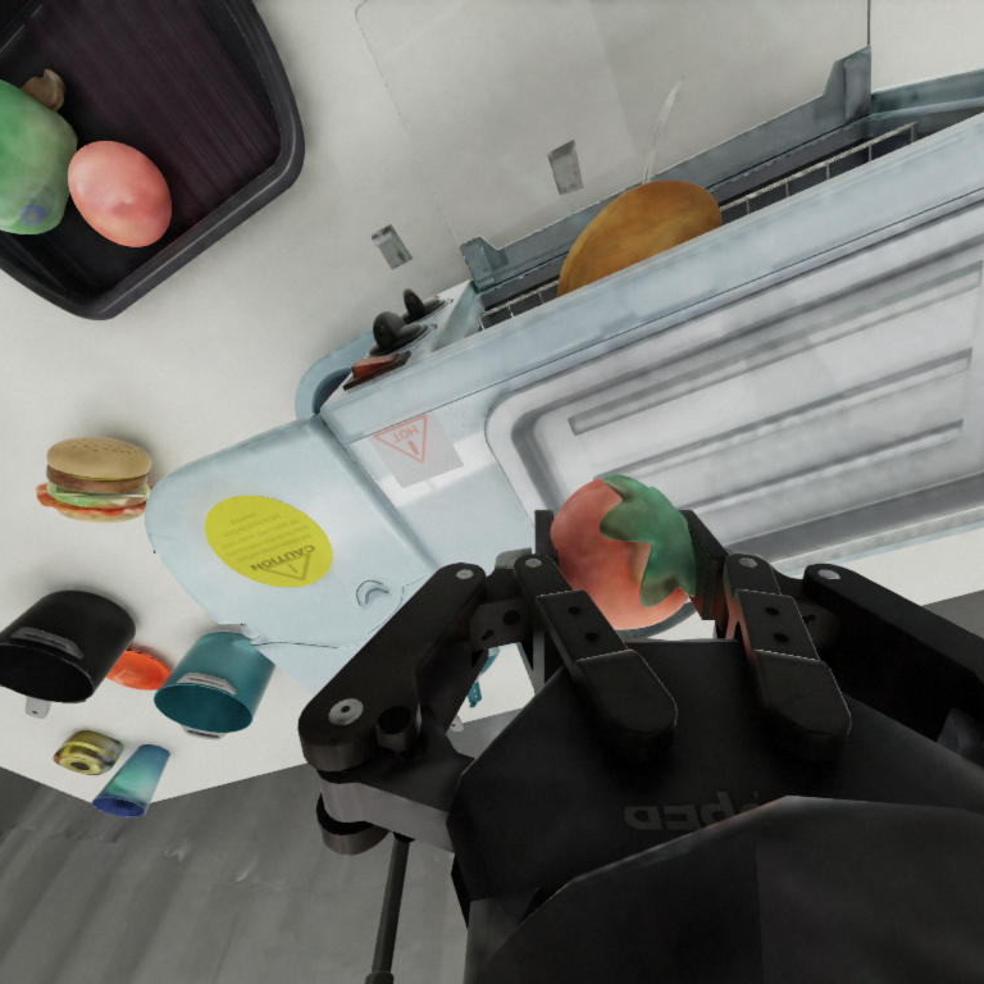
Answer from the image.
What's the gripper-frame vertical offset between the gripper's line and the green pear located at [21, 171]? (Unit: centimeters) Use a full sentence. The gripper's vertical error to the green pear, expressed in its own frame, is 15.8 centimeters up.
If we only count the gripper's forward direction, how far is the green pear from the fingertips? (Unit: centimeters) Use a full sentence. The forward distance from the fingertips along the tool axis to the green pear is 16.3 centimeters.
How much left-right adjustment before the fingers are lined up with the green pear? (Unit: centimeters) Use a full sentence. Taken left-right from the claw, the green pear is located 33.6 centimeters left.
